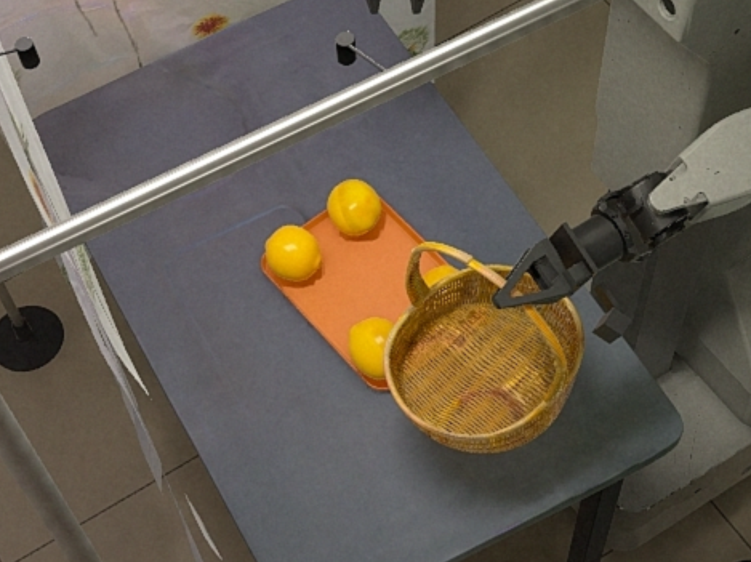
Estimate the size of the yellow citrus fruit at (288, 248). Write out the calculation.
Real size ≈ 8.1 cm
Edge pixels: (273, 233), (313, 273)
Size in pixels = √((313 - 273)² + (273 - 233)²) = 57 px
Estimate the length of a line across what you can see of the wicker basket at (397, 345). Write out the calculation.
Real size ≈ 23.6 cm
Edge pixels: (392, 328), (572, 386)
Size in pixels = √((572 - 392)² + (386 - 328)²) = 189 px
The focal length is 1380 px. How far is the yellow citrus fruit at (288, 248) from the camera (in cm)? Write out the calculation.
Depth = focal length · real size / size in pixels = 1380 · 8.1 / 57 = 196.1 cm
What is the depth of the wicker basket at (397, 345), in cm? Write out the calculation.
Depth = focal length · real size / size in pixels = 1380 · 23.6 / 189 = 172.3 cm
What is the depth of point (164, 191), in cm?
74.8
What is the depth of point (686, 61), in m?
1.648
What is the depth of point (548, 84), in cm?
309.4
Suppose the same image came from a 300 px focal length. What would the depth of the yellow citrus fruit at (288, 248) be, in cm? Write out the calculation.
Depth = focal length · real size / size in pixels = 300 · 8.1 / 57 = 42.6 cm
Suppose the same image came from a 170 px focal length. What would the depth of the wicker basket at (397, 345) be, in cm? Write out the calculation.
Depth = focal length · real size / size in pixels = 170 · 23.6 / 189 = 21.2 cm
